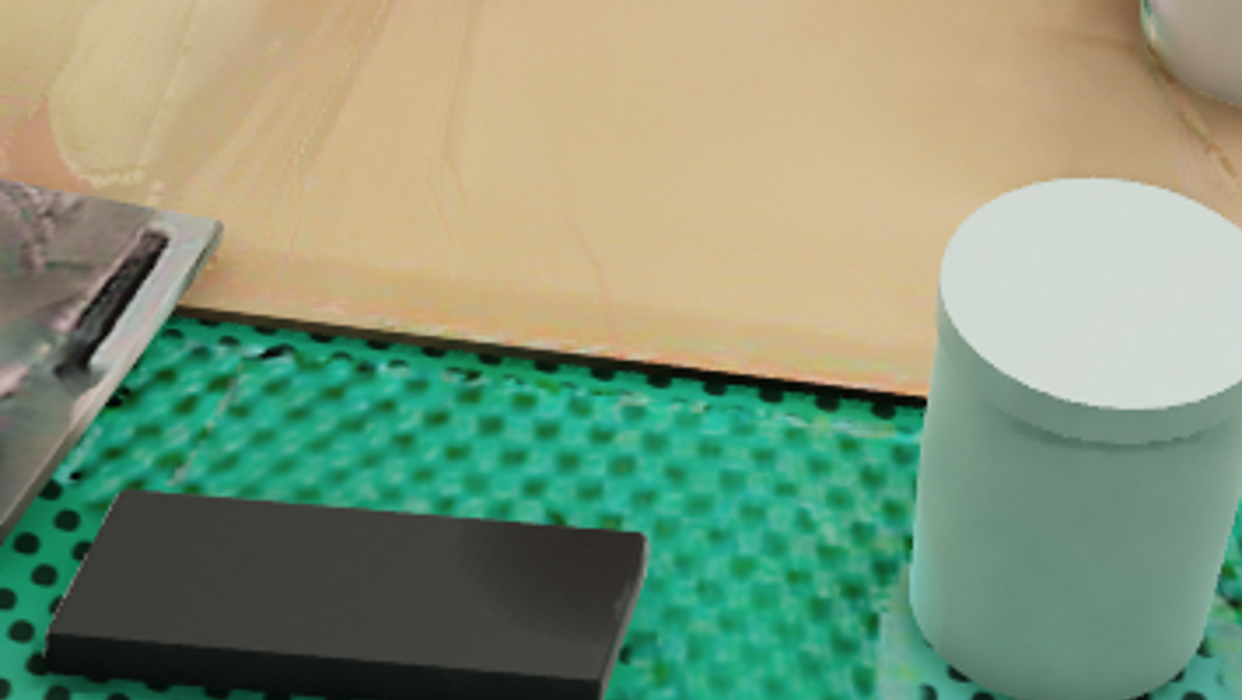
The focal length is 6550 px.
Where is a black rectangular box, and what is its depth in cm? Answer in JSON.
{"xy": [316, 572], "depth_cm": 199.9}
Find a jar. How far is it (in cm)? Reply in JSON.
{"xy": [1082, 376], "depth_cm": 192.8}
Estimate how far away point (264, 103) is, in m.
2.175
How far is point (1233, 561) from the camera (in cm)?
207.6
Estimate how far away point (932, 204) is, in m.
2.174
